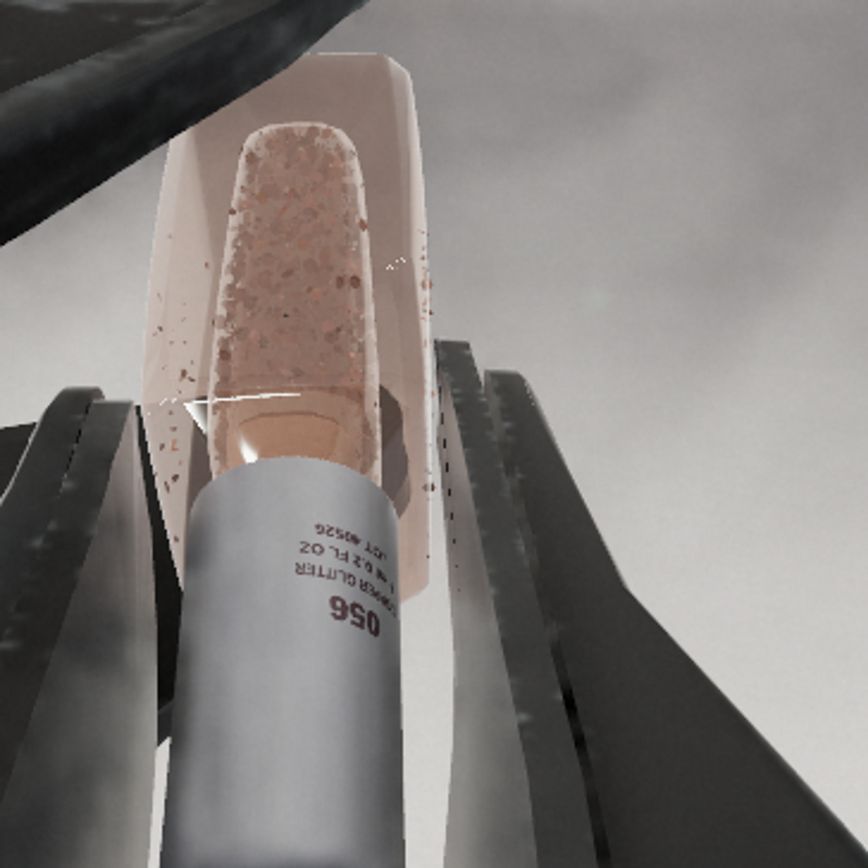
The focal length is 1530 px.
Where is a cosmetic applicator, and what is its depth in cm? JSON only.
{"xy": [280, 838], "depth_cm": 8.4}
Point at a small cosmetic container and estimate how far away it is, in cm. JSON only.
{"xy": [261, 251], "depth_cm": 10.7}
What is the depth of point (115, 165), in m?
0.10
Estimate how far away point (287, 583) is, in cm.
9.5
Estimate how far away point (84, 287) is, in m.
0.19
